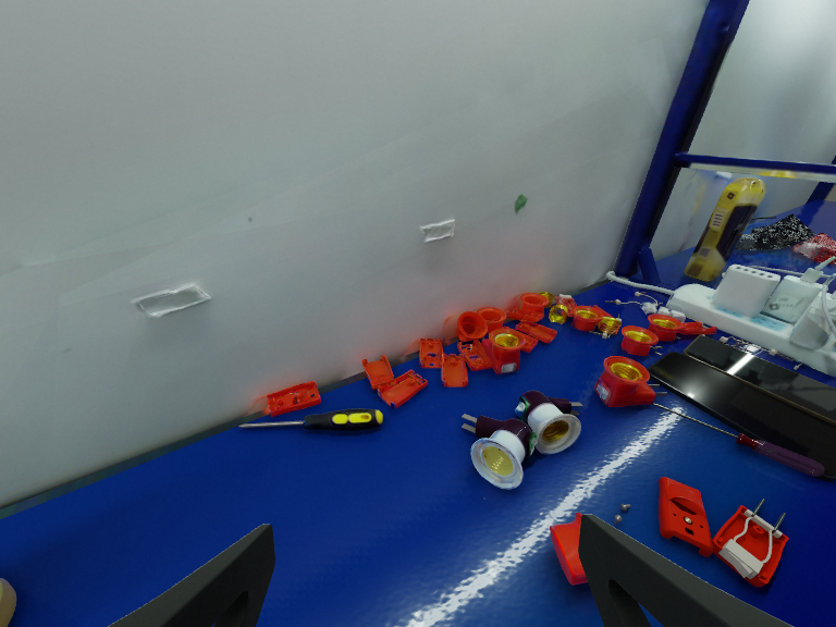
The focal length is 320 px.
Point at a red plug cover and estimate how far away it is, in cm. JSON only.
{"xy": [686, 513], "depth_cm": 25.6}
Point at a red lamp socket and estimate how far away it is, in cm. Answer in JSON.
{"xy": [662, 332], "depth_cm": 46.2}
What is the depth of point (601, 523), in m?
0.086
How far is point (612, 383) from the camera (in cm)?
34.9
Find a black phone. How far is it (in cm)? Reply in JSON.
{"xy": [734, 366], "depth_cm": 40.6}
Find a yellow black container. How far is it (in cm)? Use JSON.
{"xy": [746, 194], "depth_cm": 55.8}
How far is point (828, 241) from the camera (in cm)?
77.3
